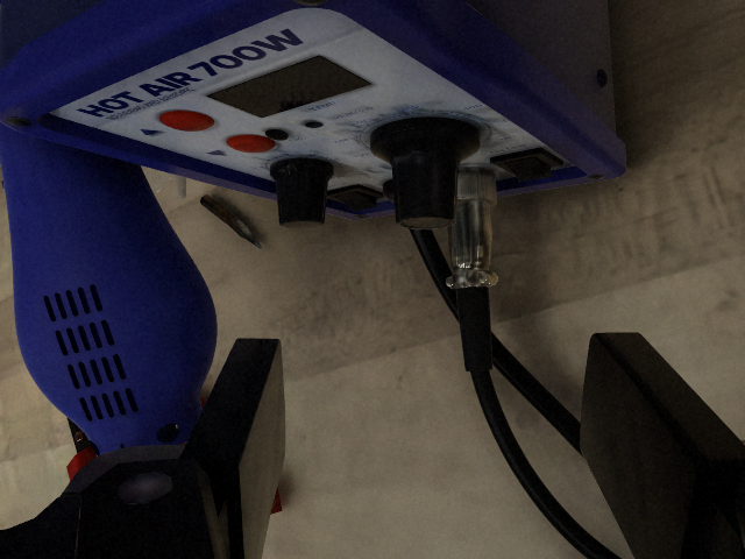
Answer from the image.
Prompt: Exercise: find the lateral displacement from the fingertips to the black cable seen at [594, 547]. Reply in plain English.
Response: It's 47 millimeters to the right.

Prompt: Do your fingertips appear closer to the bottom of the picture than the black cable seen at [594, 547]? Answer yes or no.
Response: No.

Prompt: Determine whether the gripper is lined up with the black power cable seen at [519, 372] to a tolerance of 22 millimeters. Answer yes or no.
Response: No

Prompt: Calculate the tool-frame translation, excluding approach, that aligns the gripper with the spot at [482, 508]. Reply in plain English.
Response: To center the spot at [482, 508] on the tool axis, the gripper moves 25 millimeters to the right and 85 millimeters down.

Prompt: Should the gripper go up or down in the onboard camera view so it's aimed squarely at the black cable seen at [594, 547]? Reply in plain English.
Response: Shift down, then it points at the black cable seen at [594, 547].

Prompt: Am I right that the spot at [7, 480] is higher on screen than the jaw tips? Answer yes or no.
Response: No.

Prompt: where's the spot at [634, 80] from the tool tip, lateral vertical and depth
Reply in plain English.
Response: 67 millimeters to the right, 44 millimeters up and 109 millimeters forward from the fingertips.

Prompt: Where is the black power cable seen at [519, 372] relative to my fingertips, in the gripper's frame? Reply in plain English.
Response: The hand-frame displacement from the fingertips to the black power cable seen at [519, 372] is 33 millimeters to the right, 36 millimeters down and 81 millimeters forward.

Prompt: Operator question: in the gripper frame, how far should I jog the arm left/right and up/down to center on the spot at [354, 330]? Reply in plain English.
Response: To line the gripper up with the spot at [354, 330] in its own frame, it should move 17 millimeters to the left and 45 millimeters down.

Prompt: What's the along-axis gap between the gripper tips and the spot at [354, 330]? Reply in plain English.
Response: The spot at [354, 330] is 135 millimeters ahead.

